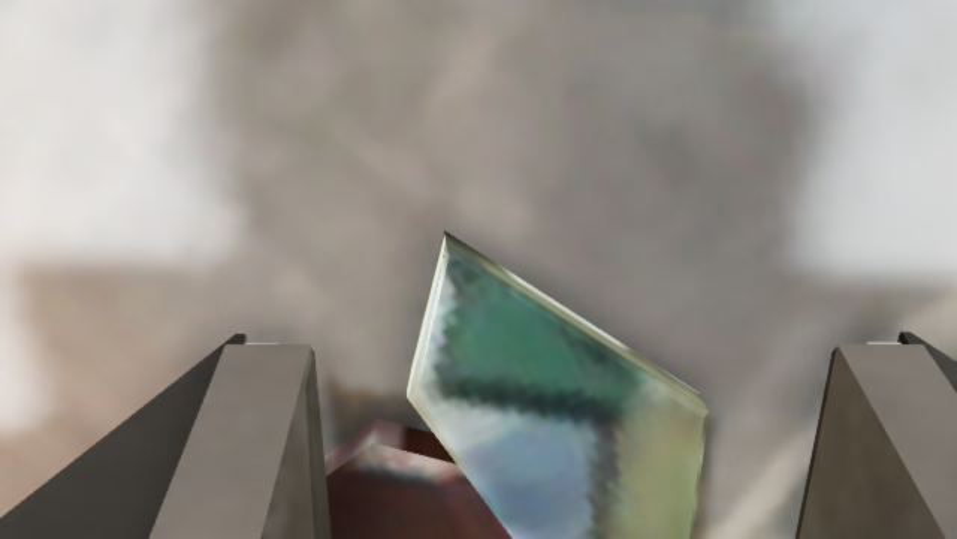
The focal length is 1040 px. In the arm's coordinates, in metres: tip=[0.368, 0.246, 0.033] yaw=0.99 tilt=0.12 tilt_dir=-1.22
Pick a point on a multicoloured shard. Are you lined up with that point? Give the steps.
Multicoloured shard: at (483, 363)
Going straight down, the gripper lands at: (565, 444)
Error right in the picture ≈ -0.007 m
Error up in the picture ≈ 0.007 m
Picture right, in the arm's axes = (cos(yaw), sin(yaw)) = (cos(0.99), sin(0.99)) = (0.549, 0.836)
Picture up, in the arm's axes = (-sin(yaw), cos(yaw)) = (-0.836, 0.549)
Move = error right * picture right + error up * picture up = -0.007 * (0.549, 0.836) + 0.007 * (-0.836, 0.549) = (-0.010, -0.002) m
New position = tip + move = (0.368, 0.246) + (-0.010, -0.002) = (0.358, 0.244) m
Distance to move = sqrt((-0.010)^2 + (-0.002)^2) = 0.010 m
Lined up (within 0.02 m)? 0.010 < 0.02, so yes
